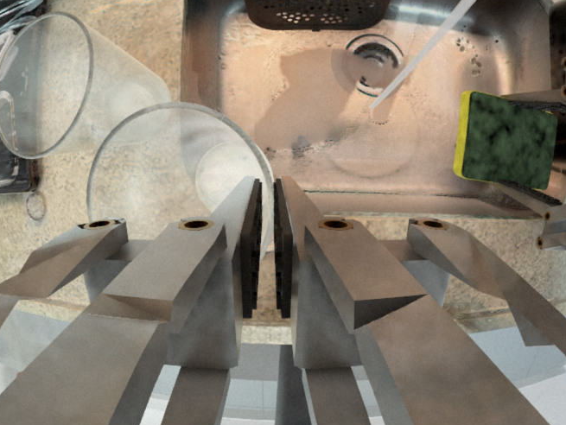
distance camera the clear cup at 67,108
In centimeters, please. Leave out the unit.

19.9

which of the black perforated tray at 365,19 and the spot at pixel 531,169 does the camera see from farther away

black perforated tray at 365,19

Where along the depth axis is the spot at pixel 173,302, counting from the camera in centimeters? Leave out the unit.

2.7

